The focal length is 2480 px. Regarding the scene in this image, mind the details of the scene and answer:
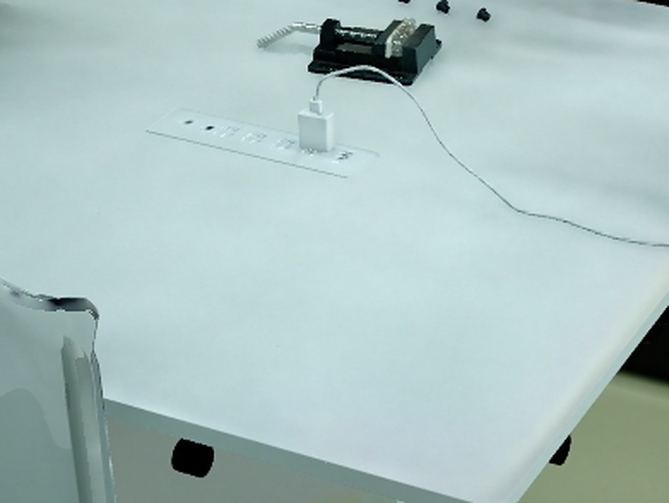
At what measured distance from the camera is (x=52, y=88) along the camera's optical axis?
3352mm

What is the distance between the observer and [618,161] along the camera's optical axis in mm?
3122

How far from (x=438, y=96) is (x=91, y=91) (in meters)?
0.47

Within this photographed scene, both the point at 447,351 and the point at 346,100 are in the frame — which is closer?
the point at 447,351

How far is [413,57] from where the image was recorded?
3326 millimetres

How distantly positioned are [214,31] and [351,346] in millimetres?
848

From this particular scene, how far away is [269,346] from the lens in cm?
277.8

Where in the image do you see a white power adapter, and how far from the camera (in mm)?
[312, 127], 3148 mm

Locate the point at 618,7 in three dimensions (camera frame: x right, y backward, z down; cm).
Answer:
(40.3, -351.4, -34.6)

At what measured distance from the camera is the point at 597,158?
10.273 feet

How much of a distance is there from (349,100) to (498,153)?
0.811ft

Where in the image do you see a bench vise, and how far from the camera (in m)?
(414, 55), 3.324 m

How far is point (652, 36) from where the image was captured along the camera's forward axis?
3429 mm

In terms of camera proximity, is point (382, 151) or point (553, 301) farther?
point (382, 151)

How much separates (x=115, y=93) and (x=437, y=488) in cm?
100.0

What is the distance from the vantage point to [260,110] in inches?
128.96

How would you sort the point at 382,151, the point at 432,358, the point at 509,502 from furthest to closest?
the point at 382,151 → the point at 432,358 → the point at 509,502

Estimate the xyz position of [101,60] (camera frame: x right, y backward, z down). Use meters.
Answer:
(-0.319, -3.420, -0.262)

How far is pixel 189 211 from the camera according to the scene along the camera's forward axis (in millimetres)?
3049
